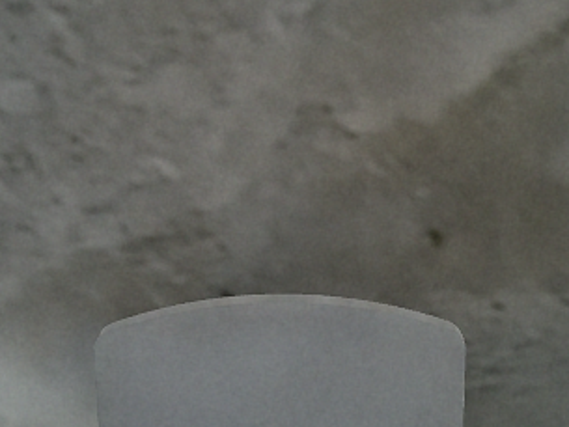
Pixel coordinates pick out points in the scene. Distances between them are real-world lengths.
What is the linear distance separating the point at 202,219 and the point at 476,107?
0.029 meters

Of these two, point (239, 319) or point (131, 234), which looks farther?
point (131, 234)

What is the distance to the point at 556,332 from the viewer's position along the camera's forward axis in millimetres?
116

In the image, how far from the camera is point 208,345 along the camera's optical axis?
7.6 cm

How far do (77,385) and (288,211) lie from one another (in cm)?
2.9

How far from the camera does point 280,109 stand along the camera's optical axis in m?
0.109

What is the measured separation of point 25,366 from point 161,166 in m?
0.026

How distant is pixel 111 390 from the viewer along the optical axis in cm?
7.7

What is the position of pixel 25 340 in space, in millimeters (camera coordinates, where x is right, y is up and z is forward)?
(-26, -13, 118)

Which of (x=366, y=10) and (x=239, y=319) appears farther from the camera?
(x=366, y=10)

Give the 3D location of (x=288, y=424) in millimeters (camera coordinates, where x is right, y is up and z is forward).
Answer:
(0, -14, 78)

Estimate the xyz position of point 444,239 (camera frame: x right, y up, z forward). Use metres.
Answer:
(0.016, -0.003, 0.113)

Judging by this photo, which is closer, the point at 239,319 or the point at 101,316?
the point at 239,319

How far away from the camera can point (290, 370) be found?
77mm

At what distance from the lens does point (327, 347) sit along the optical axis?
76 mm

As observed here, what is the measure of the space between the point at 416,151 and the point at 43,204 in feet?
0.121

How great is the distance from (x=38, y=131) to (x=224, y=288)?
24mm

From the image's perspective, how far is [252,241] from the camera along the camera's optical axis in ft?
0.373

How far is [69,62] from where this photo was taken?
109mm

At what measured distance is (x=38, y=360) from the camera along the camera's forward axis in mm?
119
